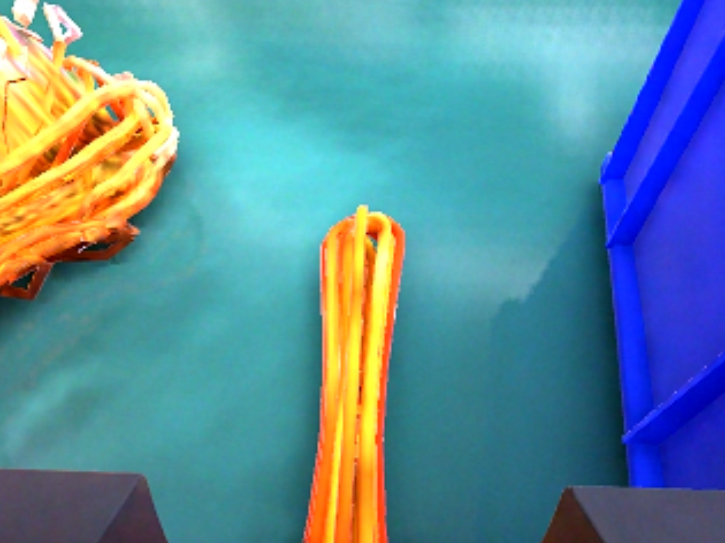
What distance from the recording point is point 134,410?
0.577 feet

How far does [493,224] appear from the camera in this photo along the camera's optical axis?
0.794ft

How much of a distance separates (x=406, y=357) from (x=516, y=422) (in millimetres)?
47

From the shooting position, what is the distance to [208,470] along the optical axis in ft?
0.538

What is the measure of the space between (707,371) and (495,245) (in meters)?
0.116

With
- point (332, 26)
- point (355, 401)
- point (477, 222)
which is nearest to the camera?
point (355, 401)

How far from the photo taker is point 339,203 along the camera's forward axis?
24.7 centimetres

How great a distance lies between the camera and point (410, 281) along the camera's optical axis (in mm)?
218

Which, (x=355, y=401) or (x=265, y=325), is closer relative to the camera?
(x=355, y=401)

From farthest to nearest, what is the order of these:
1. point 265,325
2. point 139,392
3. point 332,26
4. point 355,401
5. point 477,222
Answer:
point 332,26 > point 477,222 > point 265,325 > point 139,392 > point 355,401

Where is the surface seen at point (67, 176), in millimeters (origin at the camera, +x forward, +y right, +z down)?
(208, -127, -41)

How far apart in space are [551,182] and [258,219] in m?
0.154

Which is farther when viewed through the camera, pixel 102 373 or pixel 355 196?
pixel 355 196

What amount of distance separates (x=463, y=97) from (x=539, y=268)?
0.136m

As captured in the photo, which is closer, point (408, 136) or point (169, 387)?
point (169, 387)

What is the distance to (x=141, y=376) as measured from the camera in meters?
0.185

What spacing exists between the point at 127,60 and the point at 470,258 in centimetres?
26.3

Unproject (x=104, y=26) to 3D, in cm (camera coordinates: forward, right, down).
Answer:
(35.0, -18.6, -17.6)

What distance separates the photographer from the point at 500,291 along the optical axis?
0.217 meters

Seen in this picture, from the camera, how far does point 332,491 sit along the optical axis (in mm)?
137

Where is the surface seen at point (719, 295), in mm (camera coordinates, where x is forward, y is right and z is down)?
(142, 102, 7)

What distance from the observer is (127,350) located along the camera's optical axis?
19.1cm

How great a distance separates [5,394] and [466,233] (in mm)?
204
